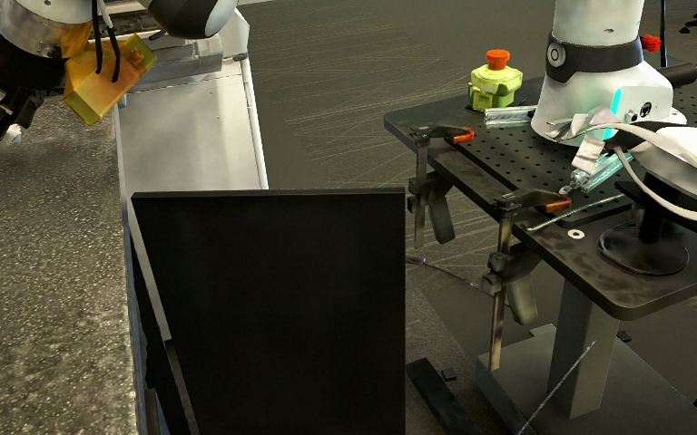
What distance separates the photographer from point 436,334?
1648mm

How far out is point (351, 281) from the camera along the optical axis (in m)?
1.081

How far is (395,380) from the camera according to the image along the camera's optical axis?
1217mm

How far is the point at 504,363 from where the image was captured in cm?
141.3

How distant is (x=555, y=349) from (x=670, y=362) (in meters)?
0.470

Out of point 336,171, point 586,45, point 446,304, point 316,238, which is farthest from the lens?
point 336,171

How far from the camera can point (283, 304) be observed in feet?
3.670

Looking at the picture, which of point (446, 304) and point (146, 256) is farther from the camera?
point (446, 304)

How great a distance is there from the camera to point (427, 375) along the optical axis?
147.8 centimetres

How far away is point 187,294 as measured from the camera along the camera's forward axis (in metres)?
1.117

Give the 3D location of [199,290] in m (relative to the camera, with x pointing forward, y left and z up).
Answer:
(1.111, 0.274, -0.134)

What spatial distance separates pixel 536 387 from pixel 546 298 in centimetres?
44.5

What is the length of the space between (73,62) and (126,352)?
0.322 meters

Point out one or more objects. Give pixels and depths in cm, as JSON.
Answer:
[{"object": "cabinet door", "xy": [301, 359], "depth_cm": 119.7}]

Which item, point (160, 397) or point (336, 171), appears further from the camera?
point (336, 171)

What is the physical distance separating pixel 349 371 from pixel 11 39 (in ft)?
2.810

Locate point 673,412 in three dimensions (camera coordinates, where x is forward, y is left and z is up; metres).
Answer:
(1.265, -0.680, -0.408)

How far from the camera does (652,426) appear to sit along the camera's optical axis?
1.240 m
